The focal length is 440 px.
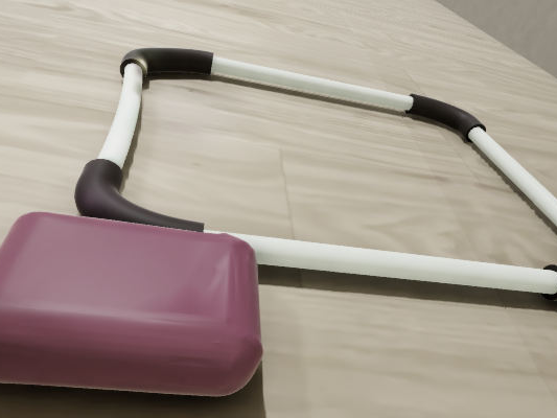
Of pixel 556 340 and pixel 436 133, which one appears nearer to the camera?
pixel 556 340

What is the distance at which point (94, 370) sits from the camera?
151mm

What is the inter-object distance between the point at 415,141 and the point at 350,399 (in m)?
0.306

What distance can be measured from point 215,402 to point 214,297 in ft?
0.141

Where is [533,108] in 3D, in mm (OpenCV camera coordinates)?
(373, -147, 641)

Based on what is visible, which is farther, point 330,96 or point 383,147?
point 330,96

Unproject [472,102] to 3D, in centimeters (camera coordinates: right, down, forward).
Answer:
(26.1, -14.3, 58.9)

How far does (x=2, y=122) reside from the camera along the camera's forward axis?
293mm

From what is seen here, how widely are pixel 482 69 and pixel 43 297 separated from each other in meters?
0.798

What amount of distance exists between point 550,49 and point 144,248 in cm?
98.1

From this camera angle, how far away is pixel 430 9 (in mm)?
1187

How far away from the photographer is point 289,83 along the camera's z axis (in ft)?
1.484

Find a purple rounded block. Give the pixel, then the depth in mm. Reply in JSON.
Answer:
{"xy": [38, 296], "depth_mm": 153}

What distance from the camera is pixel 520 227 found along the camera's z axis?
348mm

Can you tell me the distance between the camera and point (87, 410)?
0.161m

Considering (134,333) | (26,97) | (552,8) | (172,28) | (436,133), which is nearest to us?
(134,333)

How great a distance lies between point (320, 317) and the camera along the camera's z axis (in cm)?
22.4

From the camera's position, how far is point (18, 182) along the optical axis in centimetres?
25.0
